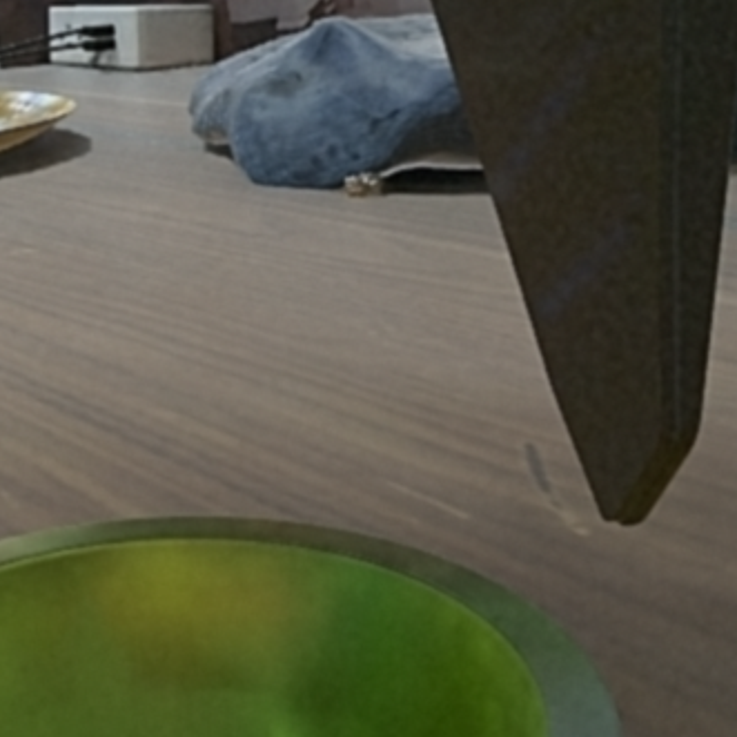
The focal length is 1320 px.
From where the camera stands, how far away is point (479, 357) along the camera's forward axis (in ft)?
0.928

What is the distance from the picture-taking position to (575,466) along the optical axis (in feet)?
0.733

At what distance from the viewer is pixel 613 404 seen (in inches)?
3.96

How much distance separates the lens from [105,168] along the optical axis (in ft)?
1.783

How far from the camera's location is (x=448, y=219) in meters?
0.426

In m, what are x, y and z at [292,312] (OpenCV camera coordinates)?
(-0.019, -0.013, 0.319)

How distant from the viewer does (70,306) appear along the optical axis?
0.327 meters

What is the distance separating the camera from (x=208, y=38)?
3.317 feet

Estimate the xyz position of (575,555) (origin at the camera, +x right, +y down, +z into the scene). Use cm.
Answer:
(2.9, 2.7, 19.1)

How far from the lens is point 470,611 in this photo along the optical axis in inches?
3.69

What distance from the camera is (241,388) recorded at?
26.3 centimetres

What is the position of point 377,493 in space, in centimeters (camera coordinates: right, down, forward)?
(0.1, 2.0, 21.2)
